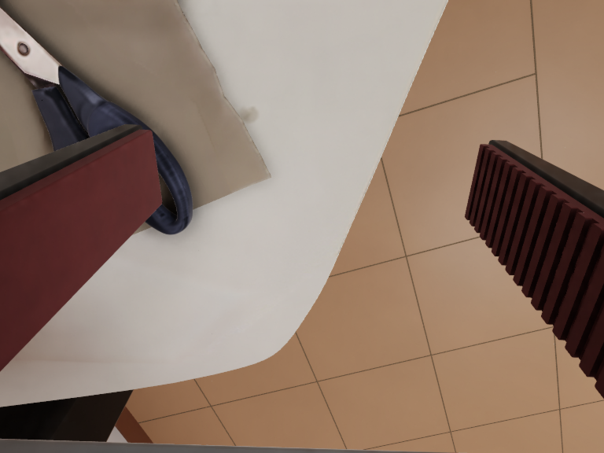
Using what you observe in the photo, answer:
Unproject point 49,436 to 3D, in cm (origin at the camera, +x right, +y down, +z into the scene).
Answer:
(-33.6, 28.1, 55.3)

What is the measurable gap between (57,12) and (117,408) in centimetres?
69.8

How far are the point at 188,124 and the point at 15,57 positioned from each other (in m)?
0.092

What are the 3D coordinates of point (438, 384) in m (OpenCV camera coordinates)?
(0.485, 0.561, 1.383)

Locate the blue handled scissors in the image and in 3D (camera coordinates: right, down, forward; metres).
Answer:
(5, 37), at (-0.153, -0.098, 0.215)

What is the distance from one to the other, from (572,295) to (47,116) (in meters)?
0.258

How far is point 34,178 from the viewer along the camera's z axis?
0.069 meters

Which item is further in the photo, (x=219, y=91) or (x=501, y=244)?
(x=219, y=91)

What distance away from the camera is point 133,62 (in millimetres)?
223

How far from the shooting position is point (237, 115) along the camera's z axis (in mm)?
232

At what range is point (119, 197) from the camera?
0.092 metres

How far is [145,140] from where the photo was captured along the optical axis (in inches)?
4.08

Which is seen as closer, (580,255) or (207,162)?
(580,255)

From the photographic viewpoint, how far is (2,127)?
0.242 m

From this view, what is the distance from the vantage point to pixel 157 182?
11.2 centimetres

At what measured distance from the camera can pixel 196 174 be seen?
0.250 metres
